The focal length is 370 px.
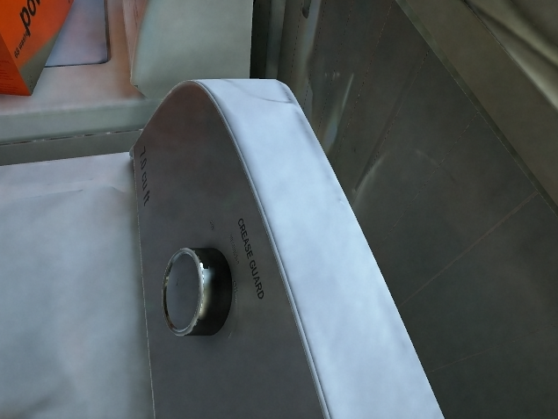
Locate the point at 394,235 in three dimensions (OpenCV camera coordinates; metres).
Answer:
(0.147, 0.034, 0.474)

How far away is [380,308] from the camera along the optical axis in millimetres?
177

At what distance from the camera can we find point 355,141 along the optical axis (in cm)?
53.6

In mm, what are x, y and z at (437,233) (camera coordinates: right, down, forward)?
(165, 25, 390)

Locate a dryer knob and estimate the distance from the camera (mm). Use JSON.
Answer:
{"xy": [191, 271], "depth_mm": 210}

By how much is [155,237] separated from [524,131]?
0.296 m

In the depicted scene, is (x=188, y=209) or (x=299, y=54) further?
(x=299, y=54)

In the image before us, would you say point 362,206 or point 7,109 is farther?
point 362,206

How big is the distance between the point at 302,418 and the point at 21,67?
18.00 inches

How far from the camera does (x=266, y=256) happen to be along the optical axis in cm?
19.0

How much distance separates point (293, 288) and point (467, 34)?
0.280m

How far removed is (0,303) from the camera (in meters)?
0.311

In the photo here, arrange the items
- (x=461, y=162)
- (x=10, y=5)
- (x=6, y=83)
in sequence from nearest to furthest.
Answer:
(x=461, y=162) → (x=10, y=5) → (x=6, y=83)

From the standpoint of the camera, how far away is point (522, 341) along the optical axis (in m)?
0.306

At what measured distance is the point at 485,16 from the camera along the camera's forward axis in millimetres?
305

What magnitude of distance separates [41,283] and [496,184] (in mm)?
394

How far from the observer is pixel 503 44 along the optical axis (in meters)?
0.287

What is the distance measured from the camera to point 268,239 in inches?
7.49
